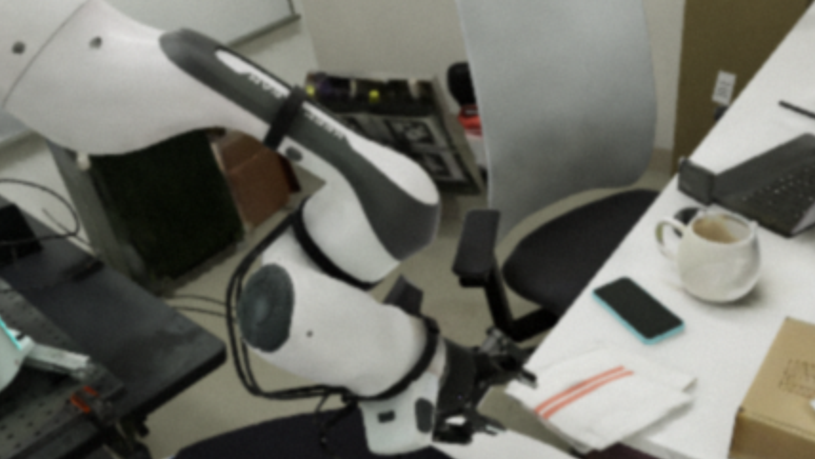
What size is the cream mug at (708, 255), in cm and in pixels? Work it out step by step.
Real size ≈ 14.6 cm
Edge pixels: (662, 255), (761, 255)
Size in the image = 761 - 662 = 99 px
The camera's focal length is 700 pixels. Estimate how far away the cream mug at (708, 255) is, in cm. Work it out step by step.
Distance from the camera = focal length · real size / size in the image = 700 · 14.6 / 99 = 103.2 cm
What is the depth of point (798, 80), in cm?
155.5
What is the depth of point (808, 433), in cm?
71.2
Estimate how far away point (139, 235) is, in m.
2.35
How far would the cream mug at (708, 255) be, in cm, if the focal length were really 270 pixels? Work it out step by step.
Distance from the camera = focal length · real size / size in the image = 270 · 14.6 / 99 = 39.8 cm
